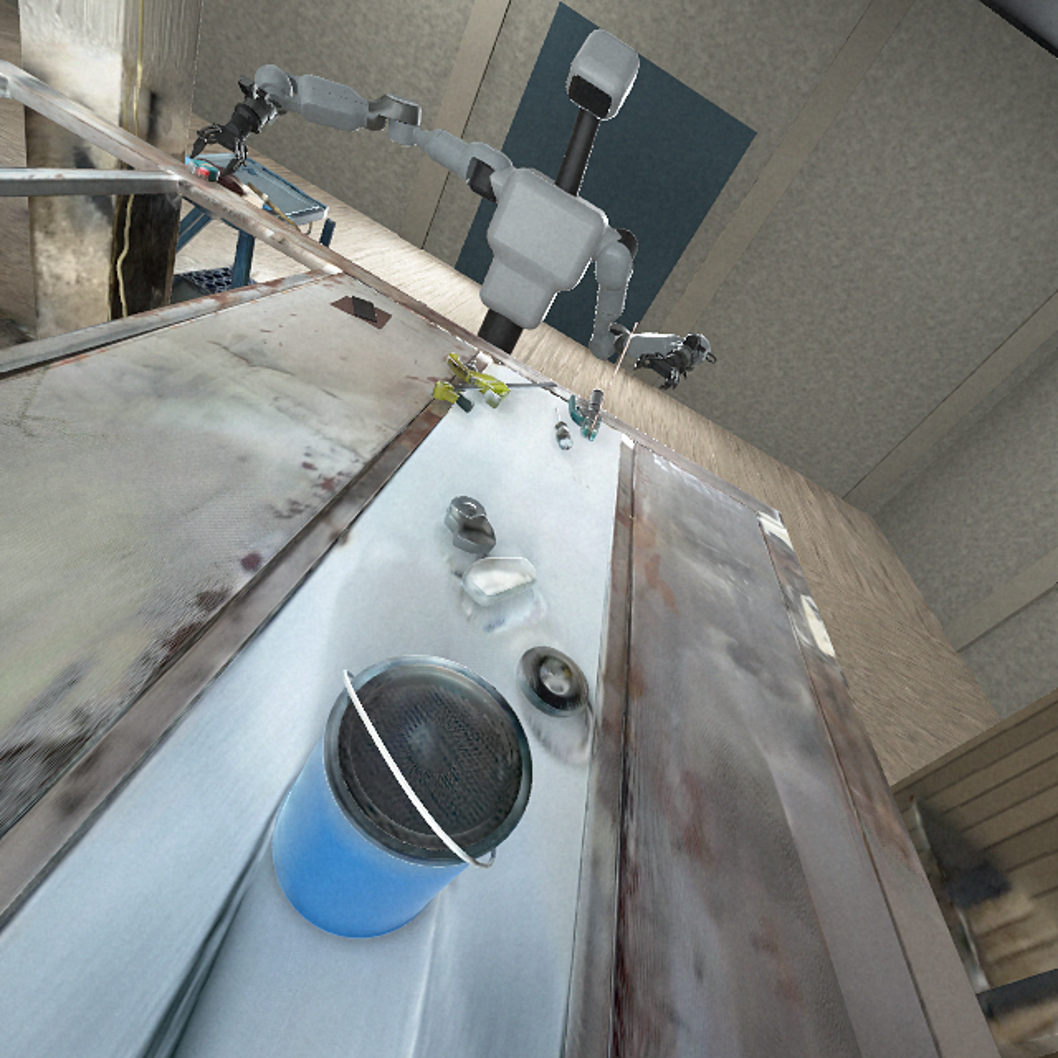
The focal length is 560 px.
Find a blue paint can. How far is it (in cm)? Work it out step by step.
Position in the image: (339, 875)
Edges: (307, 758), (498, 846)
Size in pixels = √((498 − 307)² + (846 − 758)²) = 210 px
Actual size ≈ 15.3 cm
Distance from the camera = focal length × actual size ÷ size in pixels = 560 × 15.3 ÷ 210 = 40.8 cm
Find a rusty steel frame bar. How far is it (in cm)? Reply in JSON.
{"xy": [238, 215], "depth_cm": 144.2}
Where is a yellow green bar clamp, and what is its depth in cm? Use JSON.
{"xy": [491, 395], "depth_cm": 125.3}
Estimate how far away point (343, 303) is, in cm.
132.1
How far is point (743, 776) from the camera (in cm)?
80.1
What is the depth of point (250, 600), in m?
0.635
